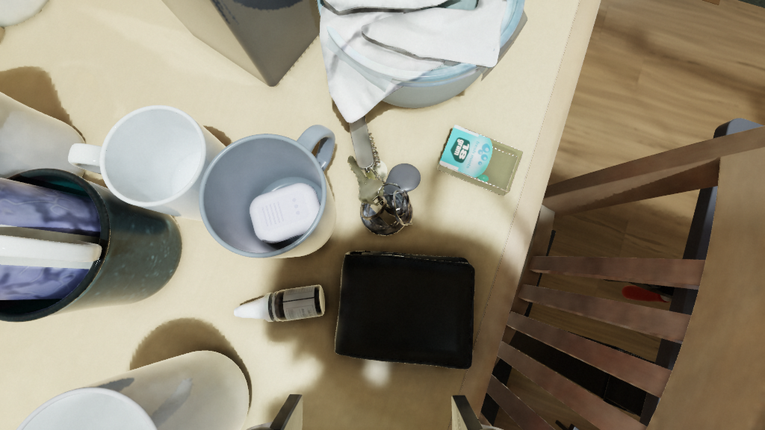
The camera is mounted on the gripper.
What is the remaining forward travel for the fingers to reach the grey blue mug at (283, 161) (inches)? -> 3.0 inches along the approach axis.
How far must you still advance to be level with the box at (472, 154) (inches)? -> 4.2 inches ahead.
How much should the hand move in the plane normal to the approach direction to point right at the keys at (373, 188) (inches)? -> Shift 0.2 inches left and 5.7 inches up.
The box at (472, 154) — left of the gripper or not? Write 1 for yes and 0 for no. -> 0
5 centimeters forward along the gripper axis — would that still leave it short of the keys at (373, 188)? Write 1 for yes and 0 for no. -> 1
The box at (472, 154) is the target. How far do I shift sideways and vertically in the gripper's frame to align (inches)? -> Shift 3.4 inches right and 6.9 inches up.
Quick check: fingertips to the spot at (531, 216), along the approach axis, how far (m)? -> Estimated 0.118 meters.
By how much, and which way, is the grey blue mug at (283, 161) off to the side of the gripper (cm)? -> I'd say 7.9 centimeters left.
